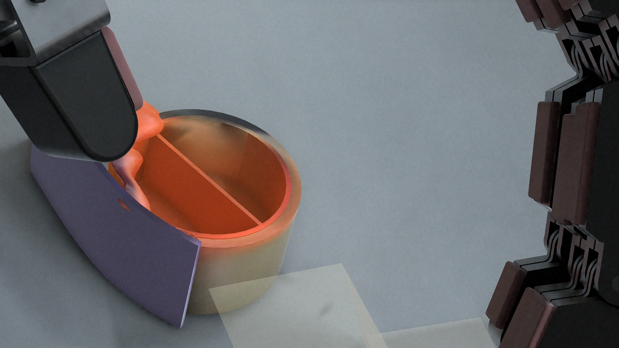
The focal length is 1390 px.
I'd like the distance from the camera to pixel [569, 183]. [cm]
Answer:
Around 34.4 cm.
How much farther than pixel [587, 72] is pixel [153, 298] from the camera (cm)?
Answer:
23.4 cm.
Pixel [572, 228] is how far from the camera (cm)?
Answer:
Estimated at 36.1 cm.
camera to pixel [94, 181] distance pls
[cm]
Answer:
Roughly 62.8 cm from the viewpoint.
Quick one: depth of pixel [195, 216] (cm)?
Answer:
The camera is 66.6 cm from pixel [195, 216].
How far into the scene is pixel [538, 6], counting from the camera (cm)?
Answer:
38.2 cm, roughly.
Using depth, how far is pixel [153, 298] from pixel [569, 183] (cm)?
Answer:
Somewhere around 32.6 cm.
